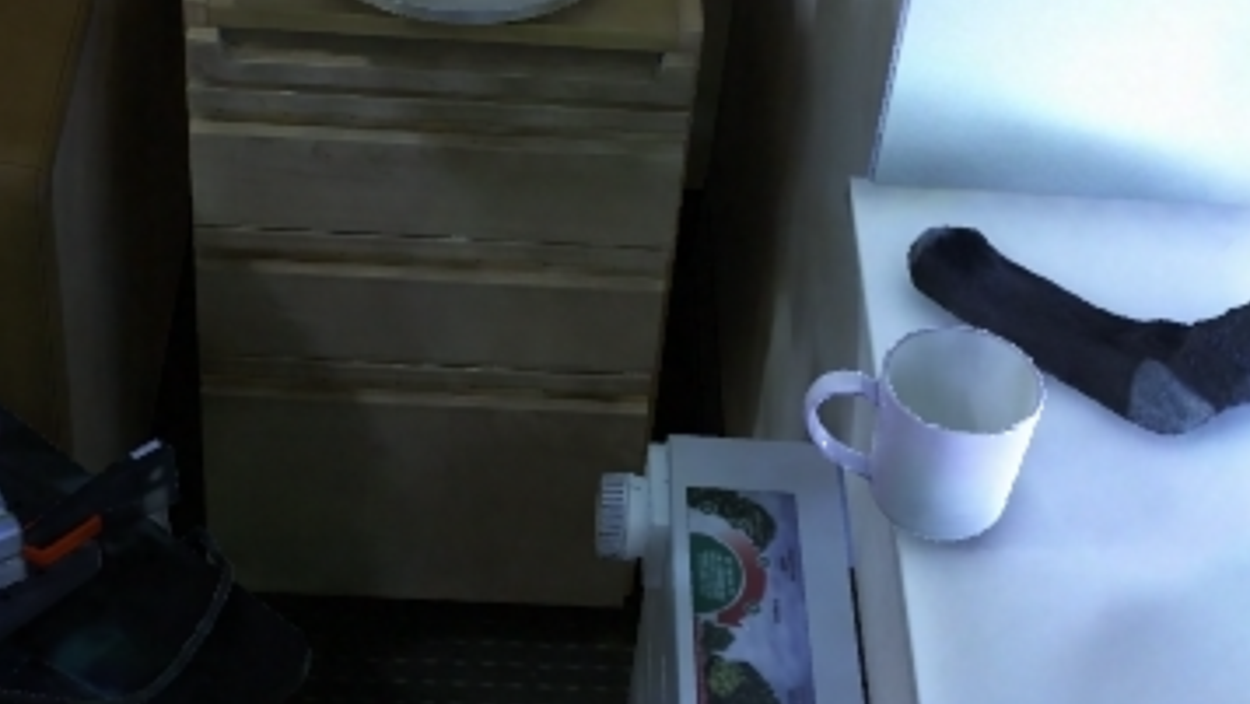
The span of the white mug near column 964, row 408 from edge to edge is 12cm.
The camera sees the white mug near column 964, row 408 at a depth of 146cm.
